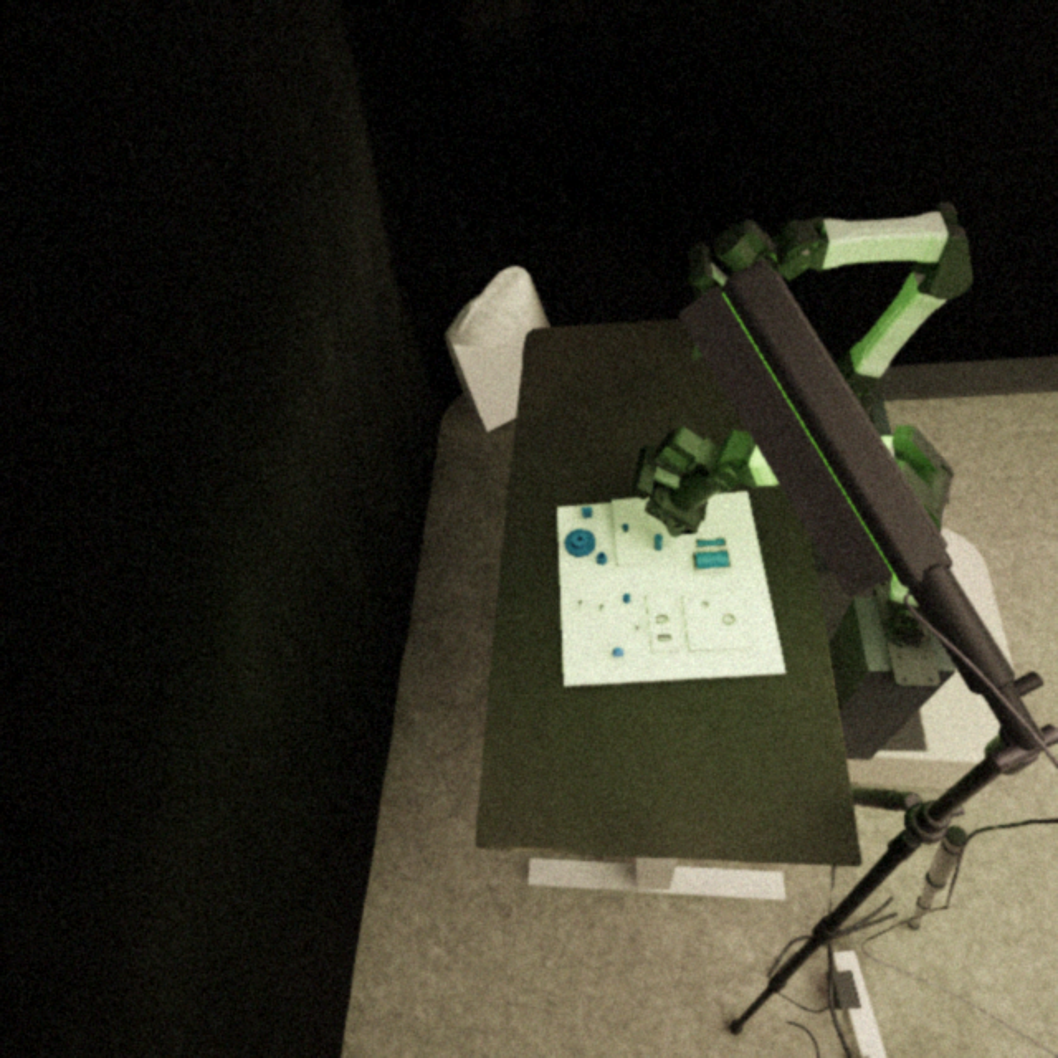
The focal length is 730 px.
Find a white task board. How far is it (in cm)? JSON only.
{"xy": [701, 609], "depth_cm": 132.1}
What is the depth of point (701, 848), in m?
1.12
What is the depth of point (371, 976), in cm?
184.1
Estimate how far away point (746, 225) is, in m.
1.18
